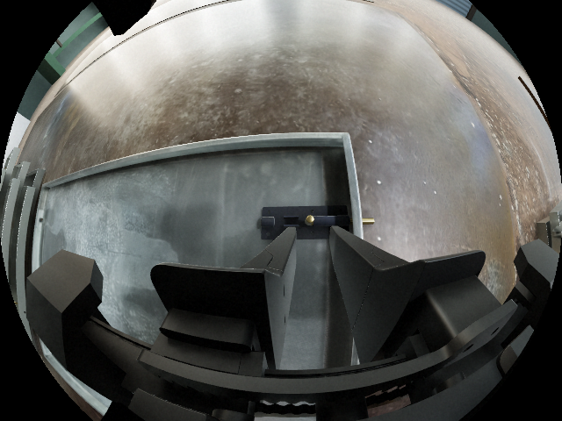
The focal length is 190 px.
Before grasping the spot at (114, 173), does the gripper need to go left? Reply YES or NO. YES
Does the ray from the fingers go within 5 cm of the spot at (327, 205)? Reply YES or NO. YES
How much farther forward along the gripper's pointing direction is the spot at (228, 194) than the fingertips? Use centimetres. 7.0 cm
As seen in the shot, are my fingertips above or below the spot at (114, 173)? below
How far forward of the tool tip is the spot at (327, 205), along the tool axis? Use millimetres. 59 mm
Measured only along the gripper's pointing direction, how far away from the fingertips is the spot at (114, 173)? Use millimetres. 94 mm
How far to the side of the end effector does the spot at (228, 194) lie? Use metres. 0.070 m left
